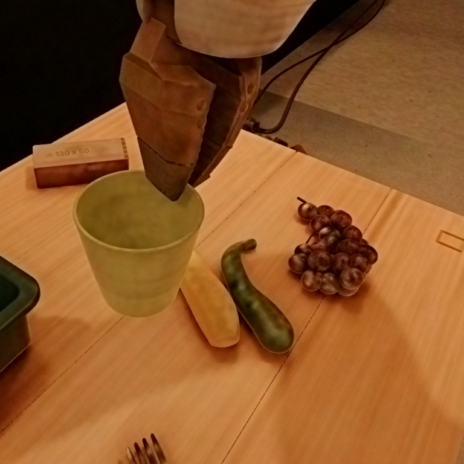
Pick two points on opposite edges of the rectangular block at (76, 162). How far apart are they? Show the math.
True size ≈ 12.2 cm
Edges: (33, 167), (128, 158)
Size in pixels = √((128 - 33)² + (167 - 158)²) = 95 px
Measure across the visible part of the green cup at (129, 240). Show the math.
True size ≈ 7.4 cm
Edges: (75, 223), (189, 260)
Size in pixels = √((189 - 75)² + (260 - 223)²) = 120 px
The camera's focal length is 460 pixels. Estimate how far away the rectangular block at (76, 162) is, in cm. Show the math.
Distance from the camera = focal length × true size / size in pixels = 460 × 12.2 / 95 = 59.1 cm
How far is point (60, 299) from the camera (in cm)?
47.1
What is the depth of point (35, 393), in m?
0.396
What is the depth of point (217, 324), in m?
0.418
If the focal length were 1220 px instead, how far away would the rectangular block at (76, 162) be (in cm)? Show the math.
Distance from the camera = focal length × true size / size in pixels = 1220 × 12.2 / 95 = 156.7 cm
